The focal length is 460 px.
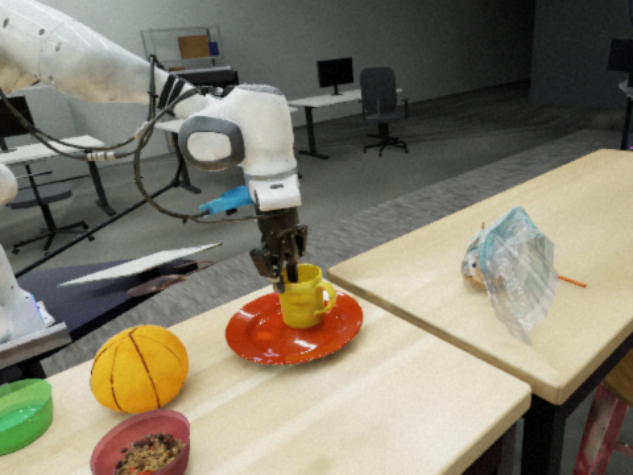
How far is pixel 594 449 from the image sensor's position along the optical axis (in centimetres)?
116.5

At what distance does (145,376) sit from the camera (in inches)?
27.08

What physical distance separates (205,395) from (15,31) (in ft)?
1.990

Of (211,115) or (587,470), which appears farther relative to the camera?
(587,470)

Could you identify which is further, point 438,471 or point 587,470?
point 587,470

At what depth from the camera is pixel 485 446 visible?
0.615 m

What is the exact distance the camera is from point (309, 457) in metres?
0.604

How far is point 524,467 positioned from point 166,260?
103.1 centimetres

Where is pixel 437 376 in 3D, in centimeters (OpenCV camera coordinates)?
(19.3, 22.2, 71.6)

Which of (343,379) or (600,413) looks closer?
(343,379)

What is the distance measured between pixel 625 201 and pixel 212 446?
51.74 inches

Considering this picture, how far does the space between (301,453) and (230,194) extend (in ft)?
1.375

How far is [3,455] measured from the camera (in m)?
0.679

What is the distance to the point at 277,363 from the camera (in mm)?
754

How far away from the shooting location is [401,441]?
23.93 inches

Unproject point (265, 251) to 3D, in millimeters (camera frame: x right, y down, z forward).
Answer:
(-82, 23, 762)

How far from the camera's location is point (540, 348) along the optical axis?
2.436ft
